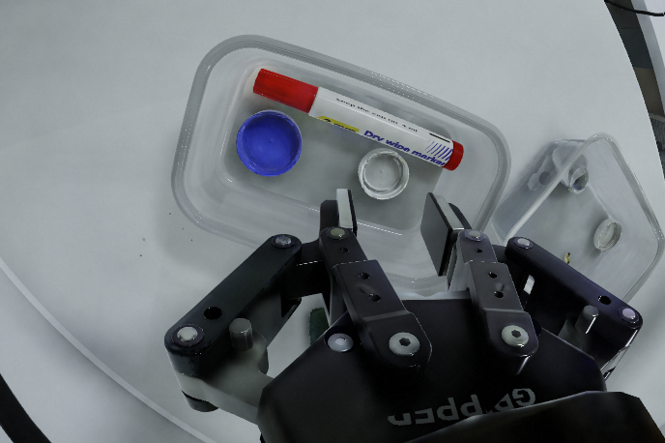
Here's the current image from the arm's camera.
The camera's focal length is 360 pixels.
Query: Work out how much the end effector should move sideways and vertically to point at the blue bottle cap at column 273, row 131. In m, please. Format: JSON Positive means right and down.
Result: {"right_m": -0.062, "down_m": -0.020}
Query: wrist view, how much up or down to line the jaws with the marker at column 423, row 140, in m? Format: JSON Count down as positive.
Result: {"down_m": -0.017}
Query: Check whether the point at column 558, row 77 sits less than 0.29 m away from the jaw tips. Format: JSON
Result: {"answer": true}
Query: Would the gripper have to move left or right to meet the white cap at column 392, row 172? Format: JSON
Result: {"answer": "right"}
Query: What forward advance puts the fingertips level with the marker at column 423, row 140, in m? Format: JSON
Result: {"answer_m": 0.056}
